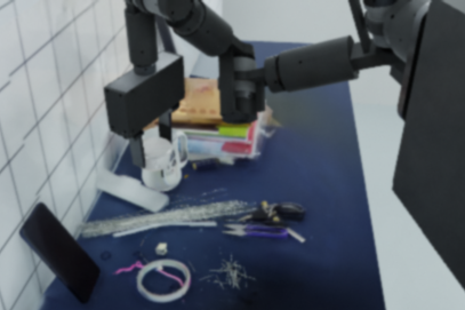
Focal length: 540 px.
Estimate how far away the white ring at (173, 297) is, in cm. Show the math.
Actual span ~ 8.9 cm
Opposite edges: (137, 280), (190, 280)
Span in pixels = 190 - 137 = 53 px
Depth = focal length * actual span / span in pixels = 540 * 8.9 / 53 = 90.7 cm
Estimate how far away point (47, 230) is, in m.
0.85
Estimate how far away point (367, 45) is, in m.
0.86
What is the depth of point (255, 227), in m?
1.02
